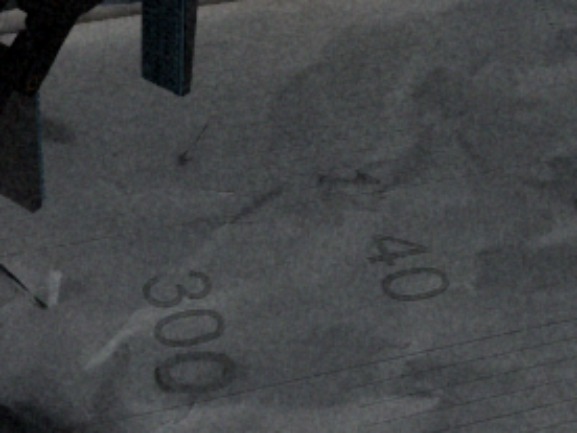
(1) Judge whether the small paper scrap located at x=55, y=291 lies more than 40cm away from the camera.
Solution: Yes
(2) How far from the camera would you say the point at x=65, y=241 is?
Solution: 61.5cm
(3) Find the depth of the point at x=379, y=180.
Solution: 65.8cm
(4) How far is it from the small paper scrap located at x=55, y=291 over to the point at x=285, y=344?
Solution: 10.0cm
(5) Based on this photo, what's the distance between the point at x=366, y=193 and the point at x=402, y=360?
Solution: 10.6cm
